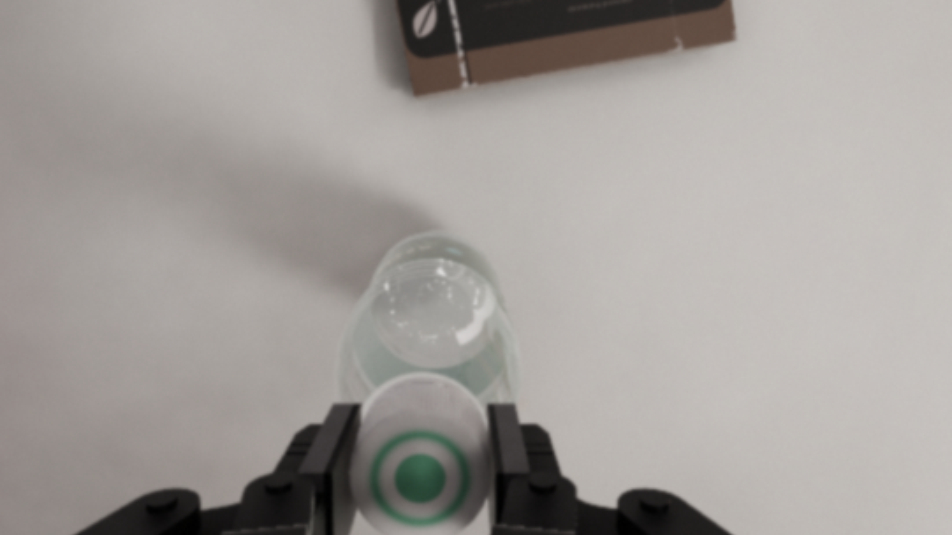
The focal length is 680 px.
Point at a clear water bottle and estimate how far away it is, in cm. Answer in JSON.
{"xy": [409, 300], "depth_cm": 19.1}
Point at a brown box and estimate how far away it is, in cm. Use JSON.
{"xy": [607, 16], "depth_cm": 30.7}
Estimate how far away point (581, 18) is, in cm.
30.7
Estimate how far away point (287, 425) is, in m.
0.363
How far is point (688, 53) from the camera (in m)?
0.343
